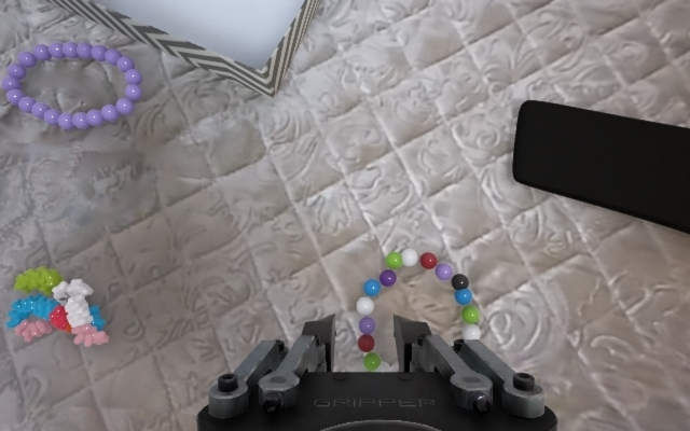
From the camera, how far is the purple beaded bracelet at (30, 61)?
Around 267 mm
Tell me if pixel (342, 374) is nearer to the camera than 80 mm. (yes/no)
No
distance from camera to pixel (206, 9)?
Around 274 mm
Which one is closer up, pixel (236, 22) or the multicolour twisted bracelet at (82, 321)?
The multicolour twisted bracelet at (82, 321)
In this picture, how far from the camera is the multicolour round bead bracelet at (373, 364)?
Around 232 mm
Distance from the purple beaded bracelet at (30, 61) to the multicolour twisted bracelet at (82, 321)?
Around 162 mm
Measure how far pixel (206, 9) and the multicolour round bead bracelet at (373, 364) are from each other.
Around 234 mm
